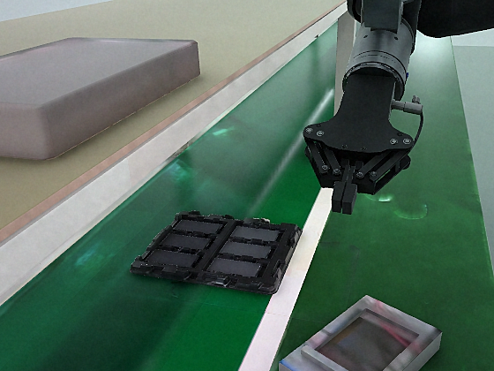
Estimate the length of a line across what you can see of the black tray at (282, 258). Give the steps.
True size ≈ 26.3 cm
Opposite edges: (153, 238), (290, 260)
Size in pixels = √((290 − 153)² + (260 − 238)²) = 139 px
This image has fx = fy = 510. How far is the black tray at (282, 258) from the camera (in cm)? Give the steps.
Depth = focal length × true size ÷ size in pixels = 510 × 26.3 ÷ 139 = 96.5 cm
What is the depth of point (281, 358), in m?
0.695
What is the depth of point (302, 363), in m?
0.641
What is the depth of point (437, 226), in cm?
100.3
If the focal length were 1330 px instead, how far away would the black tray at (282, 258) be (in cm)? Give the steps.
Depth = focal length × true size ÷ size in pixels = 1330 × 26.3 ÷ 139 = 251.6 cm
